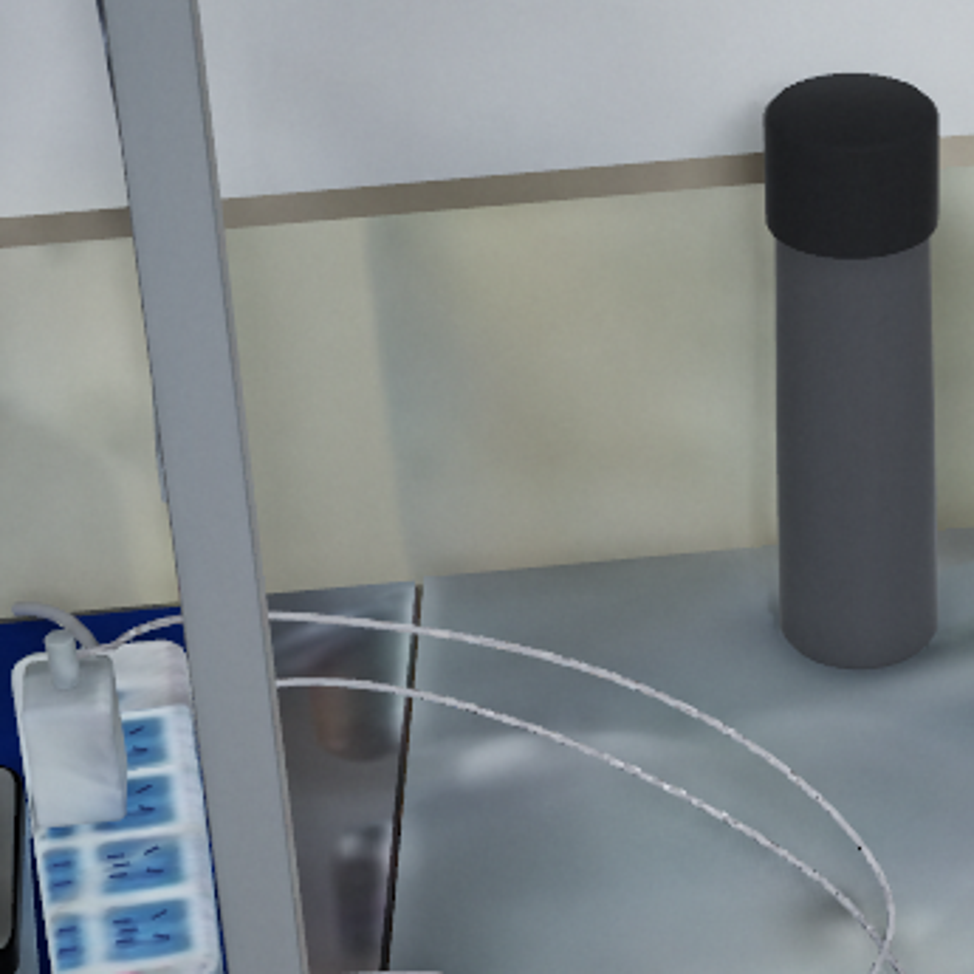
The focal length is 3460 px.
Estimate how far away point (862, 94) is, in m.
1.50
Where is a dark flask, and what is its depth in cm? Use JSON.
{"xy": [820, 213], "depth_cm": 147.6}
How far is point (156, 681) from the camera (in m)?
1.52
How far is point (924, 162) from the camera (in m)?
1.48
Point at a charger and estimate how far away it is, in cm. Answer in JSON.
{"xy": [63, 789], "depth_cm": 141.6}
